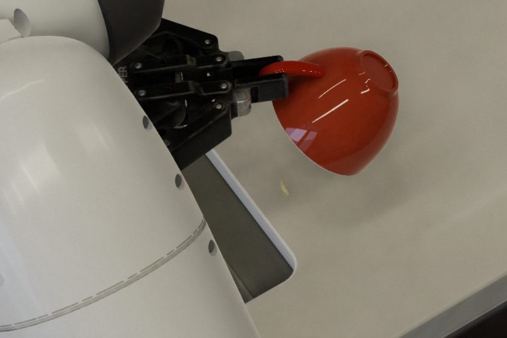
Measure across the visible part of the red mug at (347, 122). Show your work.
True size ≈ 9.1 cm
Edge pixels: (316, 50), (367, 166)
Apparent size = √((367 - 316)² + (166 - 50)²) = 127 px
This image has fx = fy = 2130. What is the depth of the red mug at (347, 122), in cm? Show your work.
Depth = focal length · true size / apparent size = 2130 · 9.1 / 127 = 152.6 cm
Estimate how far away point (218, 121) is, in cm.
146.3
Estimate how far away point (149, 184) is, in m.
0.927
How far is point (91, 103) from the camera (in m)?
0.920
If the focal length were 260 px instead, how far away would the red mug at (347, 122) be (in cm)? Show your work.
Depth = focal length · true size / apparent size = 260 · 9.1 / 127 = 18.6 cm
